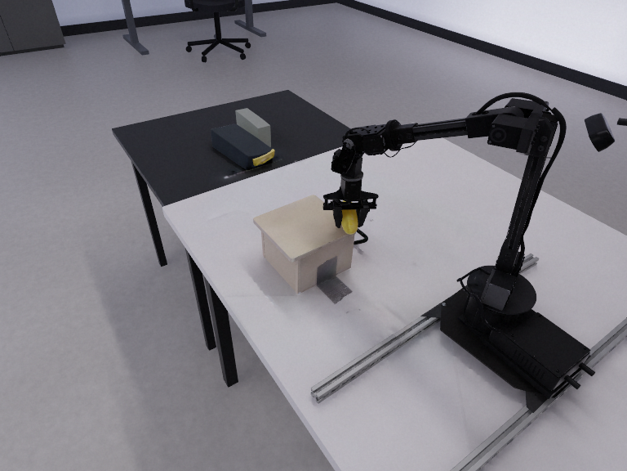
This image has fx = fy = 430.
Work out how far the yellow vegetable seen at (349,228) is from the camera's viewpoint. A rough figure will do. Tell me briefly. Roughly 0.8 metres from the viewpoint.
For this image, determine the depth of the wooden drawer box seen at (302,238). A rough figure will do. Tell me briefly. 0.8 metres.
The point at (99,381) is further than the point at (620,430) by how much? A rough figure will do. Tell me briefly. About 0.8 metres.
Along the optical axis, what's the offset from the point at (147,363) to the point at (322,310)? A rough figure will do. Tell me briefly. Looks like -0.7 metres.
